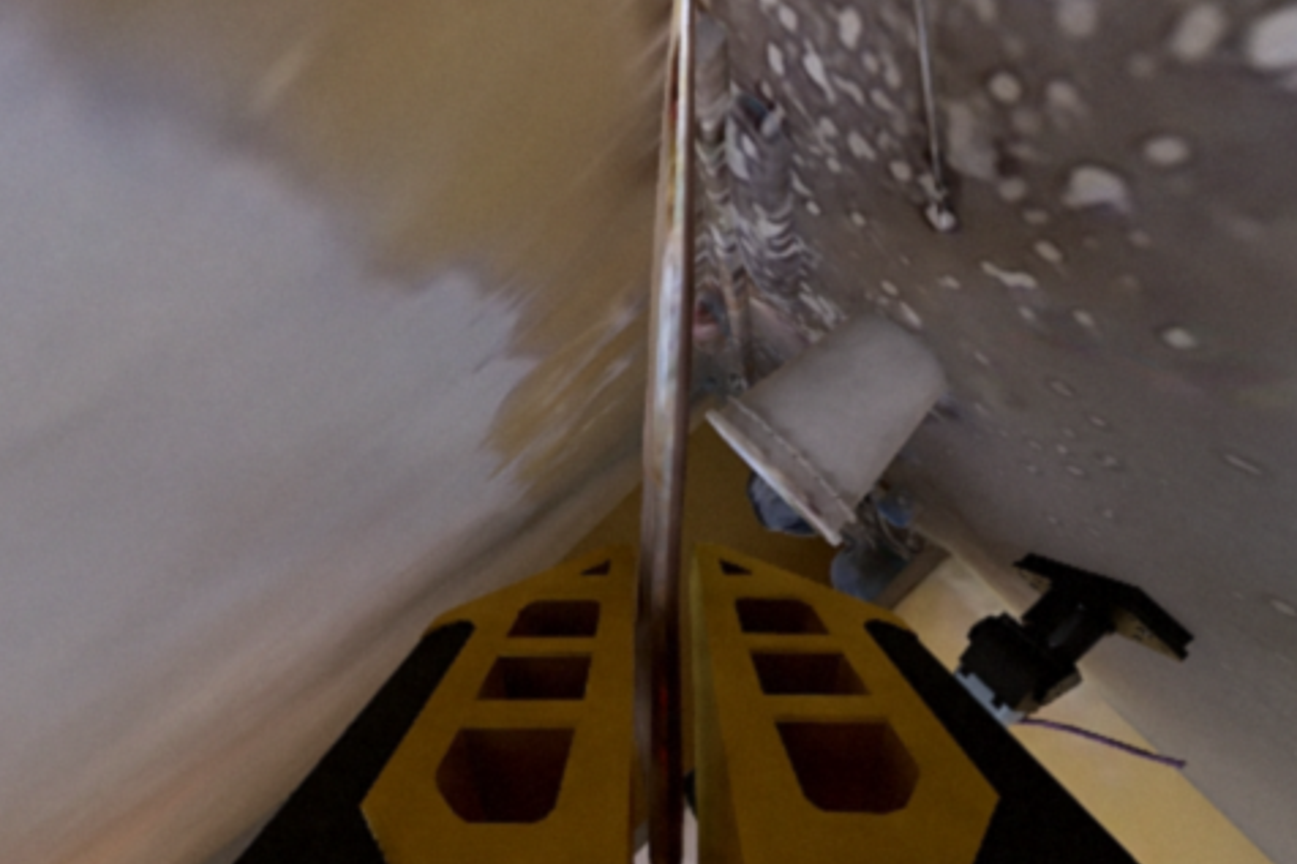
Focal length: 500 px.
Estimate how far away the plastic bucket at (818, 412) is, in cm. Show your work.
True span ~ 19.8 cm
Edges: (768, 482), (915, 335)
Span in the image = sqrt((915 - 768)**2 + (482 - 335)**2) = 208 px
Distance from the camera = focal length * true span / span in the image = 500 * 19.8 / 208 = 47.6 cm
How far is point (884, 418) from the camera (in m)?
0.461
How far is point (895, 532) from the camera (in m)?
1.284
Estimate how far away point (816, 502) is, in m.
0.449
